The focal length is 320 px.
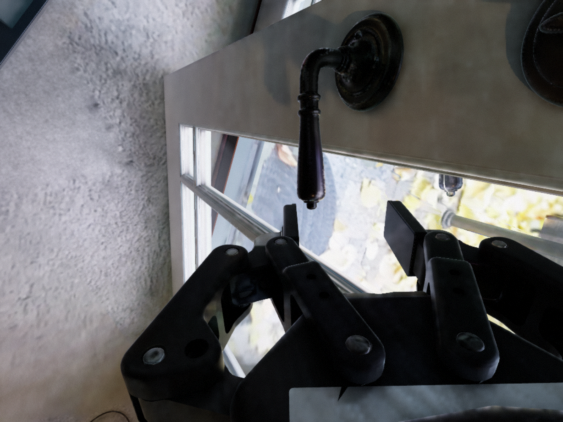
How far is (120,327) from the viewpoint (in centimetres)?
111.7

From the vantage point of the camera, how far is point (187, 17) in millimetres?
967

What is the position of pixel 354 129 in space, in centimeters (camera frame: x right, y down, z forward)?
(6.1, -6.8, 26.8)

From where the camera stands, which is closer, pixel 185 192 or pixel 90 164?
pixel 185 192

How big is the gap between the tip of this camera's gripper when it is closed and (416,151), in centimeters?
8.7

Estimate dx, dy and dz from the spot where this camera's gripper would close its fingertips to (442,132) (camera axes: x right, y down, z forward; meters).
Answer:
(0.069, -0.053, 0.028)

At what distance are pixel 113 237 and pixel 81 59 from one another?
52.2 centimetres

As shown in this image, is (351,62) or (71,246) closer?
(351,62)

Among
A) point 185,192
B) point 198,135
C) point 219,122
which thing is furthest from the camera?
point 185,192

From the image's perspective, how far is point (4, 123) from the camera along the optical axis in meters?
0.828

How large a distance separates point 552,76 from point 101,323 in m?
1.269

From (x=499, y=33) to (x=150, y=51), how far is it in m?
0.998

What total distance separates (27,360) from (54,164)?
62.7cm

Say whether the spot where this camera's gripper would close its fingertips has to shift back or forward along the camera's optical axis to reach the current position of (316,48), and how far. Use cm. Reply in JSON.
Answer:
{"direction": "forward", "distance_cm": 13.2}

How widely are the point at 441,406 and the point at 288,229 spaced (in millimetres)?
85

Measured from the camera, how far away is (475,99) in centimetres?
18.1

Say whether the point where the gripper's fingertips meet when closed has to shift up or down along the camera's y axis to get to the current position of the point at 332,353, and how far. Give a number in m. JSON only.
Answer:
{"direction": "down", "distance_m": 0.029}

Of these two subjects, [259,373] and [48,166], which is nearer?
[259,373]

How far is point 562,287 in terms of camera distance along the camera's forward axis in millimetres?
95

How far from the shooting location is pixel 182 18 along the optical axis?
0.962 metres

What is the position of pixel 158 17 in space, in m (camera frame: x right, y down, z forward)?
(-0.359, -0.563, 0.931)

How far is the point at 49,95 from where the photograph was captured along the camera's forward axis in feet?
2.815

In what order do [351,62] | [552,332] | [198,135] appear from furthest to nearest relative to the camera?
1. [198,135]
2. [351,62]
3. [552,332]

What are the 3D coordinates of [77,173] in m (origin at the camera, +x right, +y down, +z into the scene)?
(-0.596, -0.110, 0.935)

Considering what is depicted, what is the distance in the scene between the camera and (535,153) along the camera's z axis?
158 millimetres

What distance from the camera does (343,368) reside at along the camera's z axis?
0.070m

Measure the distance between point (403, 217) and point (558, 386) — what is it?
83mm
